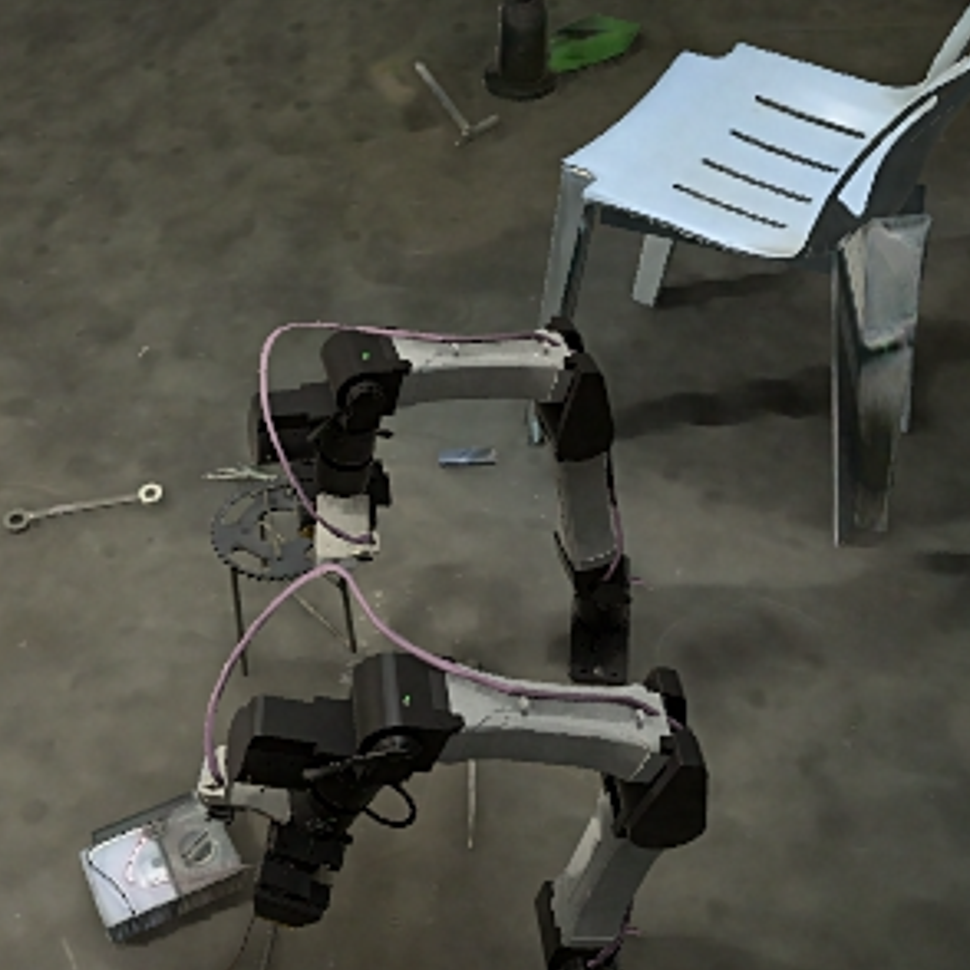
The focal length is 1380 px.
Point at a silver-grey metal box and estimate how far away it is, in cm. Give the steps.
Position in the image: (193, 856)
Endpoints: (92, 891), (227, 834)
Span in pixels = √((227 - 92)² + (891 - 834)²) = 147 px
Real span ≈ 15.2 cm
Depth = focal length · real span / span in pixels = 1380 · 15.2 / 147 = 142.7 cm
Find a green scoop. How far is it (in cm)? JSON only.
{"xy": [612, 41], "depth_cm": 266.0}
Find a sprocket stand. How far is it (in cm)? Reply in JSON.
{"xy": [242, 542], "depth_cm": 156.6}
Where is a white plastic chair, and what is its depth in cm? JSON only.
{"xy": [879, 305], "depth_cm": 158.5}
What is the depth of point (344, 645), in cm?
170.5
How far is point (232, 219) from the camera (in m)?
2.357
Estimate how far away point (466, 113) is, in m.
2.554
